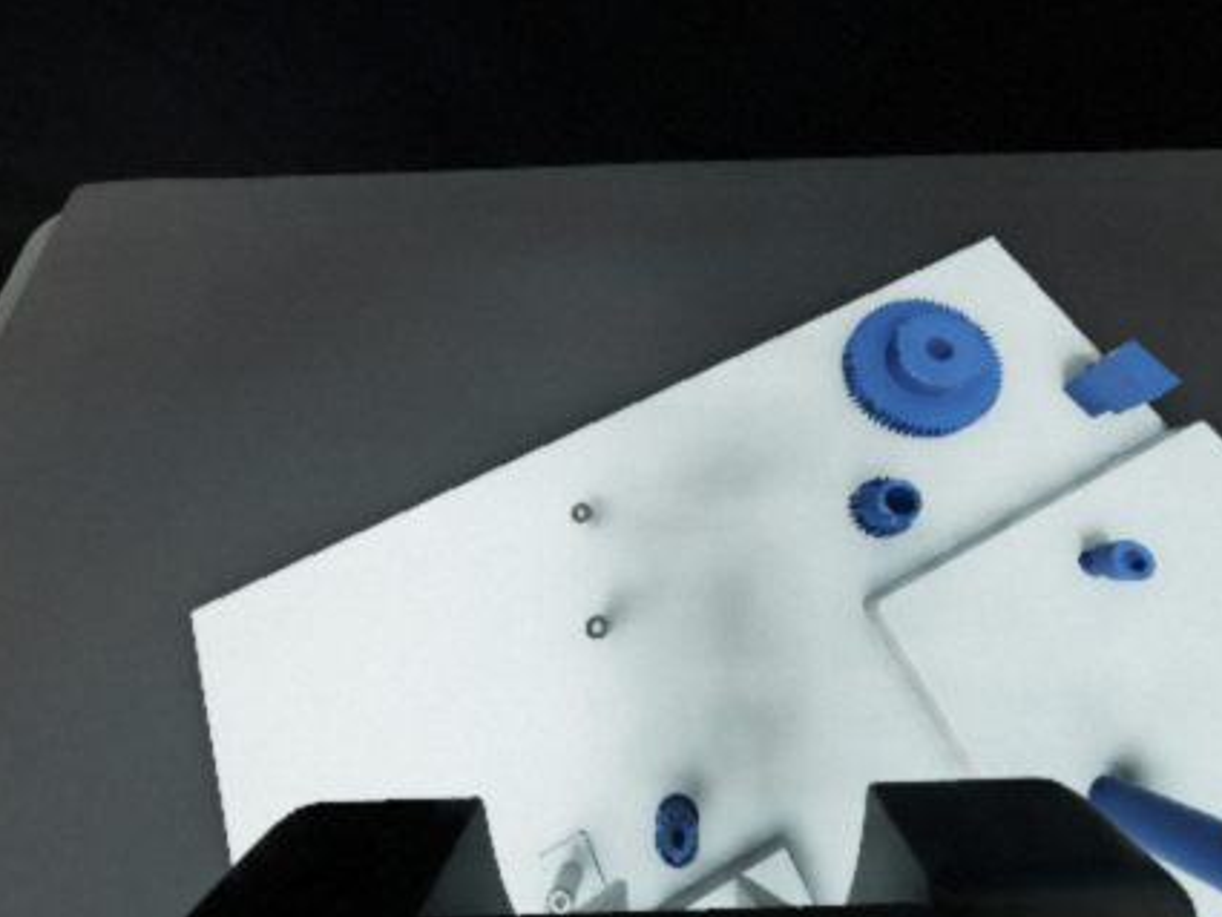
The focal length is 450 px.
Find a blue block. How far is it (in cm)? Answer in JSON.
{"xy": [1108, 378], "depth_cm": 17.1}
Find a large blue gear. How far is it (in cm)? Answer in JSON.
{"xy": [887, 355], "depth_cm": 18.5}
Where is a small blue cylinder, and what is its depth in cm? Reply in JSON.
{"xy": [1140, 564], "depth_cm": 14.3}
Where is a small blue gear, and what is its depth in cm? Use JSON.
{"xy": [869, 504], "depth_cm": 16.5}
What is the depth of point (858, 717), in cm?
15.6
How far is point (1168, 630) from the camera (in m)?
0.149
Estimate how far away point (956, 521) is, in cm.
17.5
